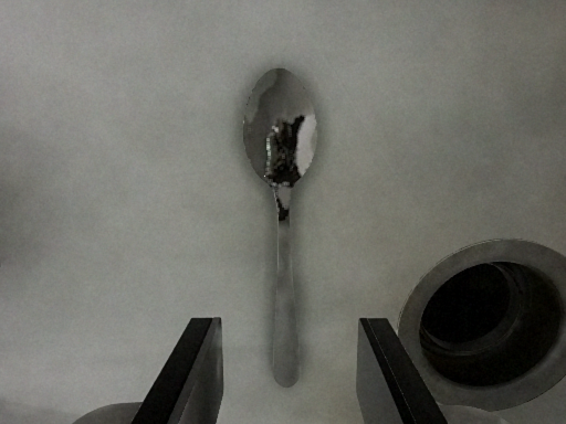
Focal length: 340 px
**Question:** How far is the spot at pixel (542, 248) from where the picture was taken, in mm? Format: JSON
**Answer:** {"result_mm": 192}

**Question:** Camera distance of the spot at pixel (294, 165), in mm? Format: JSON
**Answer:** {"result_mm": 169}

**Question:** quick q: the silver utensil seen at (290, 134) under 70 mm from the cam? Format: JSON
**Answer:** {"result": false}

